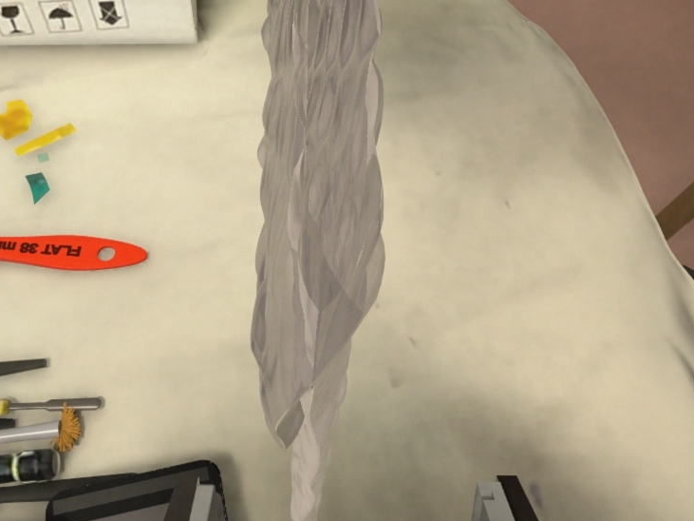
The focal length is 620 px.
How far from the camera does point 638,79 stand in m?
1.564

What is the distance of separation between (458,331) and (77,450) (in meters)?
0.196

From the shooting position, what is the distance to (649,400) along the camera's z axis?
31.8 centimetres

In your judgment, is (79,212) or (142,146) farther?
(142,146)

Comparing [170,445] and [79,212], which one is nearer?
[170,445]

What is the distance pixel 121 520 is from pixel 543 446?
0.638 feet

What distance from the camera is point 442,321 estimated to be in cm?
33.0

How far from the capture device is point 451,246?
1.162ft

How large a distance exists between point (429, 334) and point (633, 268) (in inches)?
4.99

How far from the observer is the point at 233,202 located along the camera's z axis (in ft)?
1.170

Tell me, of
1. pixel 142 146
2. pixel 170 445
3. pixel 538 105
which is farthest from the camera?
pixel 538 105

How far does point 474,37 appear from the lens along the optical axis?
44.6 cm

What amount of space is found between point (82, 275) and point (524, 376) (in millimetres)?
238

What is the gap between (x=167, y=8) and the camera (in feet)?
1.259

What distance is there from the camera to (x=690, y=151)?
1.456m

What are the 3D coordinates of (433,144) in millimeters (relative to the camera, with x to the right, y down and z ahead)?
(54, -73, 392)

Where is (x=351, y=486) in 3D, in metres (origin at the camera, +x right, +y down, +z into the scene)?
(0.002, 0.104, 0.283)
